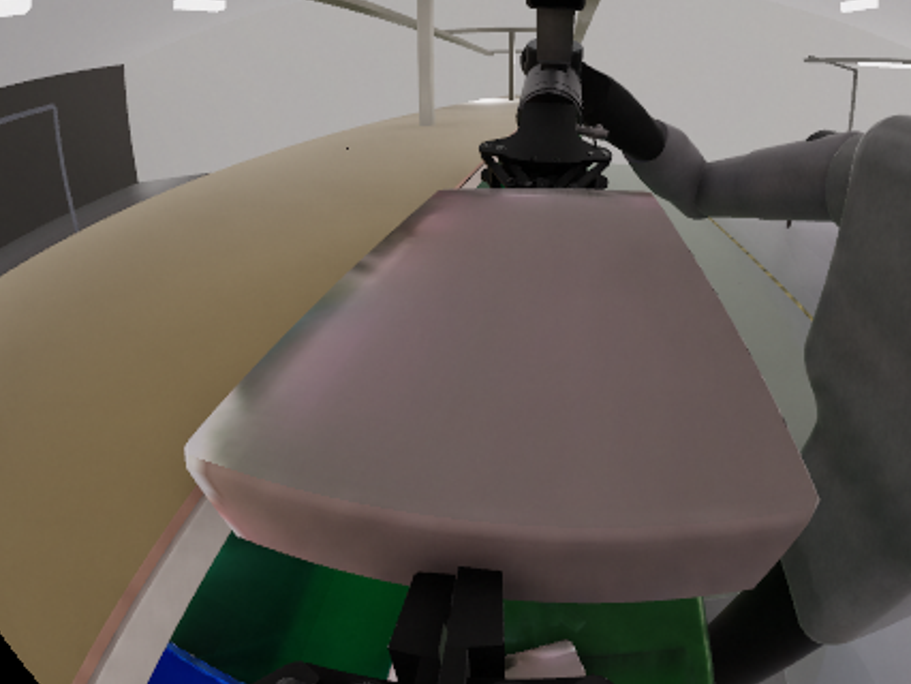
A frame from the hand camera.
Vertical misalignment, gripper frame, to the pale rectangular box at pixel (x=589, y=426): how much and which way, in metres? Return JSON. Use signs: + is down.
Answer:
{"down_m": -0.029}
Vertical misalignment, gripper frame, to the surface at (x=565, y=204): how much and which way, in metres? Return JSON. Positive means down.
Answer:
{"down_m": -0.082}
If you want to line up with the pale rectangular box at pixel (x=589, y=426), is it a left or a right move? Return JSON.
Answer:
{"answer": "right"}
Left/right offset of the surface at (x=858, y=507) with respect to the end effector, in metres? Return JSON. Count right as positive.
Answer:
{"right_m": 0.242}
